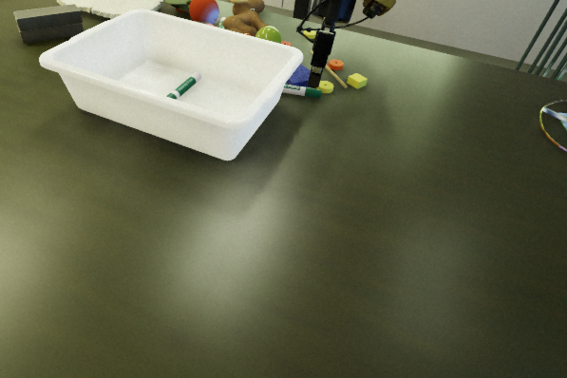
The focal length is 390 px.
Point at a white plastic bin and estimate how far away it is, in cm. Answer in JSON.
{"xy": [138, 46], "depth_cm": 79.0}
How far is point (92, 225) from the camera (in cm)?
49.6
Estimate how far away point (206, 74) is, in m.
0.783
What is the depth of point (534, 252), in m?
0.519
